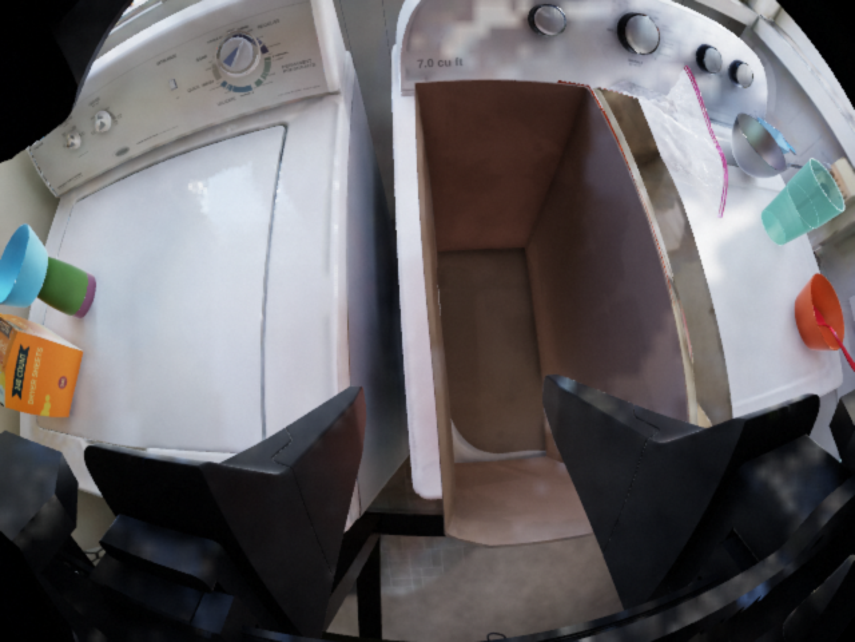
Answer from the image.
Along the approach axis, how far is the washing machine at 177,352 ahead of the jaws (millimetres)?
229mm.

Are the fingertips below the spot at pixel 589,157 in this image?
Yes.

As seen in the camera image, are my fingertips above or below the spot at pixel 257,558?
Above.

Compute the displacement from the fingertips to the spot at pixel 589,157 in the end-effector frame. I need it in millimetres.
Right by 88mm, then up by 93mm, then forward by 103mm.

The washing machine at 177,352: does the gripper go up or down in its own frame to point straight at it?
Down.

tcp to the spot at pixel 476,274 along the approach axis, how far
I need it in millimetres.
260mm.

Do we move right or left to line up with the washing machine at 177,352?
Left.

